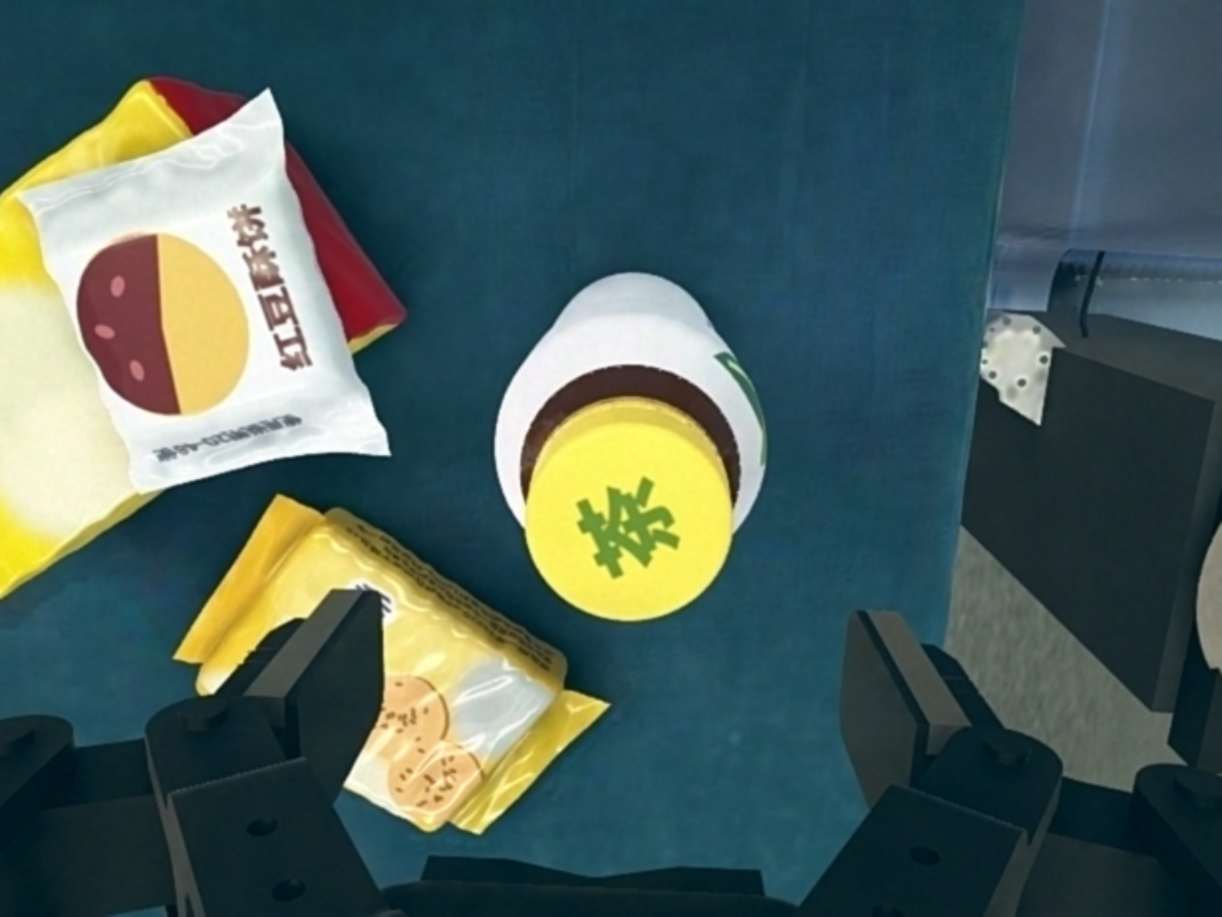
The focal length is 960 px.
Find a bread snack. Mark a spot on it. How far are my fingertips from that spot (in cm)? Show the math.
Where the fingertips would meet: at (612, 650), depth ≈ 15.5 cm
Bread snack: at (226, 387), depth ≈ 28.1 cm
Ahead = object depth − fingertip depth = 28.1 − 15.5 = 12.6 cm
Right of the fingertips ≈ -11.5 cm
Down from the fingertips ≈ -5.2 cm
Distance = √(ahead² + right² + down²) = √(12.6² + (-11.5)² + (-5.2)²) = 17.8 cm
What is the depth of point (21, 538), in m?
0.33
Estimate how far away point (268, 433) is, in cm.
30.4
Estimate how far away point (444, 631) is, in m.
0.38
